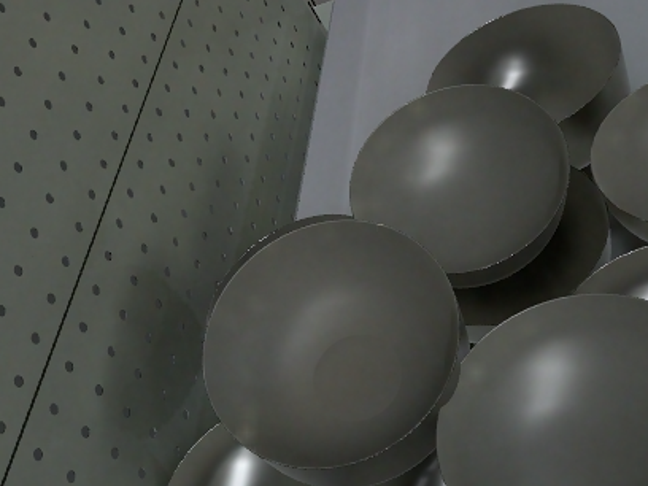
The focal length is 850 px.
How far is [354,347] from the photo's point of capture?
0.465 m

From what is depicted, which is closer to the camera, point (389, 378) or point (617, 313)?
point (617, 313)

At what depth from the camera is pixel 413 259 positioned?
44.0cm

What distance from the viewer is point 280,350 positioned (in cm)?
46.9

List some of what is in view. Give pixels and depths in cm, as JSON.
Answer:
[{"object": "bowl", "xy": [435, 164], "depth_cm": 53.4}]

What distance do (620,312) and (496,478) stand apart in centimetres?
9.4

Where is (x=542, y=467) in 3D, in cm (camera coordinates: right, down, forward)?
(10.0, 10.3, 39.2)

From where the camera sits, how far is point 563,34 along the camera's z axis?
601 millimetres

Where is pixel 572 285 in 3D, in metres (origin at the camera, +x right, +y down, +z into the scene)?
(0.147, 0.025, 0.505)

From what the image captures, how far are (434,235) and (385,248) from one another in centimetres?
7.7

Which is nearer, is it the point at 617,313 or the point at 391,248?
the point at 617,313

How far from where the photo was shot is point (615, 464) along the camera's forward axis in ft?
1.251

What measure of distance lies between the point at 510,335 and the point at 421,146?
0.168m

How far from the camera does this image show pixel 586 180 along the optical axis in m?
0.501

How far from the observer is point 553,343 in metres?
0.407

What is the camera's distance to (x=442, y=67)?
606mm

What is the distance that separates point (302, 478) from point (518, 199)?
21.3 cm

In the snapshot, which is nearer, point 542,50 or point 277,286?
point 277,286
